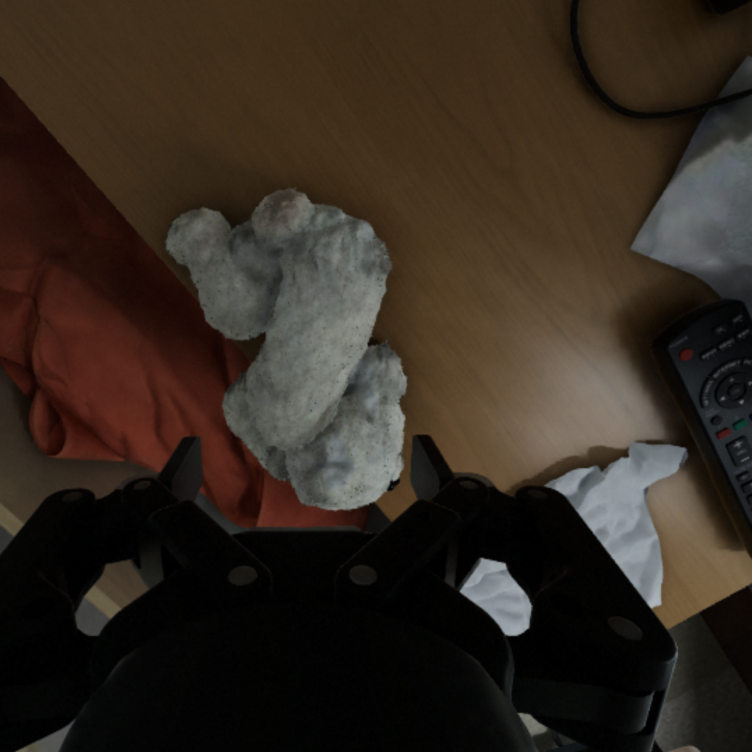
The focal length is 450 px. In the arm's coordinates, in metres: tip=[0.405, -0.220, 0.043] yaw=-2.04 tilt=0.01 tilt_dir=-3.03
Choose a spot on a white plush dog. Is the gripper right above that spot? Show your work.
White plush dog: at (336, 442)
Going straight down, the gripper lands at: (306, 409)
Offset right in the image ≈ 0.016 m
Offset up in the image ≈ -0.021 m
Image right, in the arm's axes = (cos(yaw), sin(yaw)) = (cos(-2.04), sin(-2.04)) = (-0.452, -0.892)
Image up, in the arm's axes = (-sin(yaw), cos(yaw)) = (0.892, -0.452)
Move = offset right * image right + offset up * image up = 0.016 * (-0.452, -0.892) + (-0.021) * (0.892, -0.452) = (-0.026, -0.005) m
New position = tip + move = (0.405, -0.220) + (-0.026, -0.005) = (0.379, -0.225) m
Distance to move = sqrt((-0.026)^2 + (-0.005)^2) = 0.026 m
Lined up (within 0.02 m)? 0.026 >= 0.02, so no
